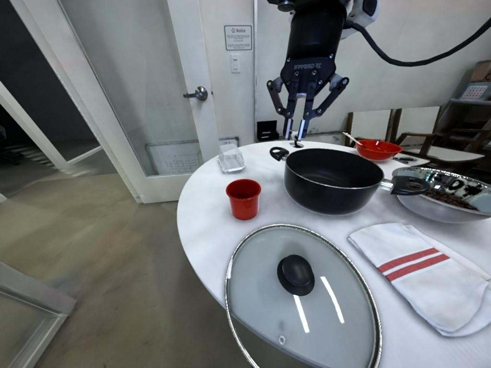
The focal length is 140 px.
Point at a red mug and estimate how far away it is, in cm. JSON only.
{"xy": [240, 194], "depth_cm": 42.6}
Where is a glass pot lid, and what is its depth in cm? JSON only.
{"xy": [321, 296], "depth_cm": 21.8}
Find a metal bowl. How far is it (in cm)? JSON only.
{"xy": [476, 198], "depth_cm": 35.2}
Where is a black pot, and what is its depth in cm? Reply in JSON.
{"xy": [323, 177], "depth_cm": 53.5}
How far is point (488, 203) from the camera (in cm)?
33.1
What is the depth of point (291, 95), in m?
0.240
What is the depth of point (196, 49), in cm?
92.7
